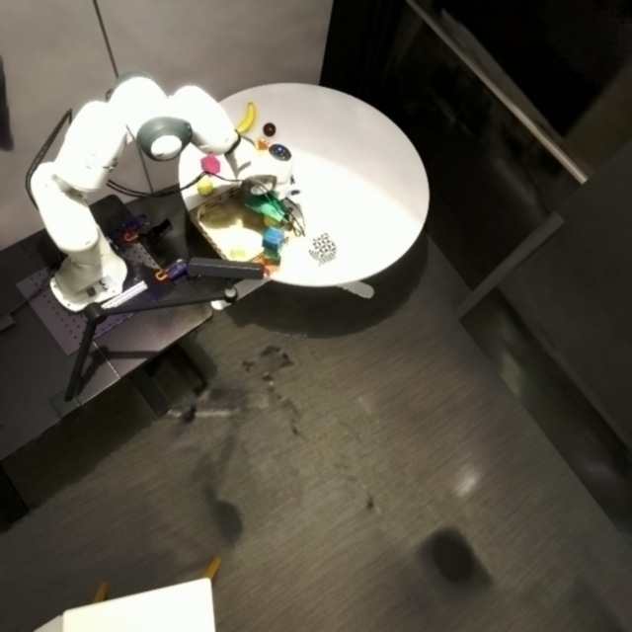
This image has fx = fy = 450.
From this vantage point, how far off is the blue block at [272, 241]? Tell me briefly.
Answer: Along the camera's viewing axis, the blue block at [272, 241] is 1.38 m out.
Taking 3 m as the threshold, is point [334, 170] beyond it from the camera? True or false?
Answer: False
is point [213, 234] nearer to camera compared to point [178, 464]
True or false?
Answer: True
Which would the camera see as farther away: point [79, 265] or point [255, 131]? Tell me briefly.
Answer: Between point [79, 265] and point [255, 131], the greater distance from the camera belongs to point [255, 131].
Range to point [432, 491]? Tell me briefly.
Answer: Along the camera's viewing axis, point [432, 491] is 2.06 m out.
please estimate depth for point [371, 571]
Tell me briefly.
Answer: The z-distance from the camera to point [371, 571] is 1.90 m.
